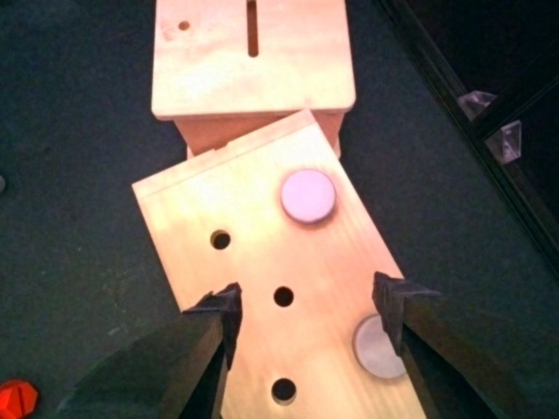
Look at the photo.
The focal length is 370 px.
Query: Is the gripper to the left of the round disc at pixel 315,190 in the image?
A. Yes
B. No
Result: A
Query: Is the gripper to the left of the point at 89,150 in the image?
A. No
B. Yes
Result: A
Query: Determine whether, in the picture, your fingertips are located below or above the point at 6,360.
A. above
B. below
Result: A
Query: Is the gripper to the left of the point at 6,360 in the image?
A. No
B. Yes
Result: A
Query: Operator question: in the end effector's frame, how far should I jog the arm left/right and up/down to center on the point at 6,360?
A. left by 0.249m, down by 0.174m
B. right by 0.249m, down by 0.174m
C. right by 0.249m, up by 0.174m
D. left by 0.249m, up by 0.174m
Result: A
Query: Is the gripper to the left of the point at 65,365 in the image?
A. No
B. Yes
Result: A
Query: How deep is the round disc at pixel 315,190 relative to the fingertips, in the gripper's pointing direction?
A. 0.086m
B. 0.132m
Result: A
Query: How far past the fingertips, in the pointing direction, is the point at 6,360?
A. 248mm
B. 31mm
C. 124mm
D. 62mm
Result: C
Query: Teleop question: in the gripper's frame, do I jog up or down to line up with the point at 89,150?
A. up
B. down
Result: B
